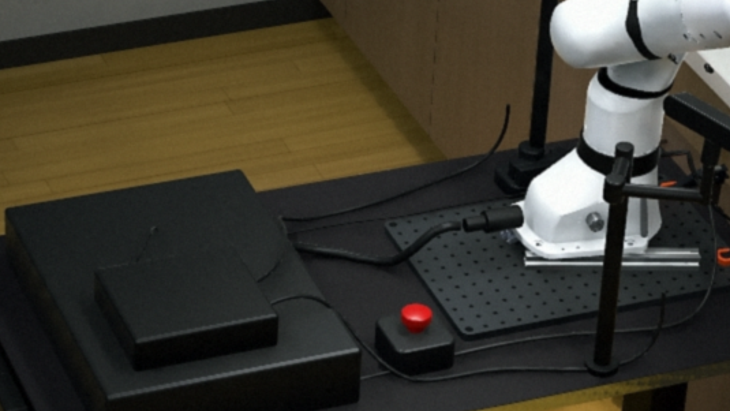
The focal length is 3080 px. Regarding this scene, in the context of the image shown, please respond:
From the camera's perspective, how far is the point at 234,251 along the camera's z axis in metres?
4.16

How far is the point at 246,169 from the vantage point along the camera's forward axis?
6153 millimetres

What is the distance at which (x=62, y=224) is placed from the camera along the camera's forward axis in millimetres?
4292

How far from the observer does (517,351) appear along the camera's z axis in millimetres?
4239

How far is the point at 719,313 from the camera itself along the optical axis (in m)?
4.34

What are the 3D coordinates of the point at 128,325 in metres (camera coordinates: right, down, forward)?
(-0.307, 0.156, 4.004)

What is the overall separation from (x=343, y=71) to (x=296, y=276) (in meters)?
2.32

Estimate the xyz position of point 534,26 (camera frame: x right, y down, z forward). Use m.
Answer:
(0.306, -0.323, 5.554)

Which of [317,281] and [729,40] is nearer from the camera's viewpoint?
[729,40]

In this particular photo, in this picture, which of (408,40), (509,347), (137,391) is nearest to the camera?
(137,391)

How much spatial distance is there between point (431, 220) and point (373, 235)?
90 millimetres

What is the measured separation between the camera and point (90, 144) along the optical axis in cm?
620.8

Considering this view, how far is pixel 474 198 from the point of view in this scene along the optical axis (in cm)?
456.8

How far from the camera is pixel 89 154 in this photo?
6173mm

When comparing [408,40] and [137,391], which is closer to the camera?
[137,391]

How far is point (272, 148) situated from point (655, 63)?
203.0 centimetres

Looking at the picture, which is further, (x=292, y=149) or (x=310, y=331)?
(x=292, y=149)

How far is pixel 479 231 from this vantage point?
446.9 cm

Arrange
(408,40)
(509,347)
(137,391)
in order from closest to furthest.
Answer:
(137,391) → (509,347) → (408,40)

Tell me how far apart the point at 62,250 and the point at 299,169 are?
1950 millimetres

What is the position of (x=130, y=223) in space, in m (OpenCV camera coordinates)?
(-0.328, 0.025, 4.304)

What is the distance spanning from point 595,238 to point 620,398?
48.04 inches

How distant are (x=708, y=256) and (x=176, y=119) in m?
2.08
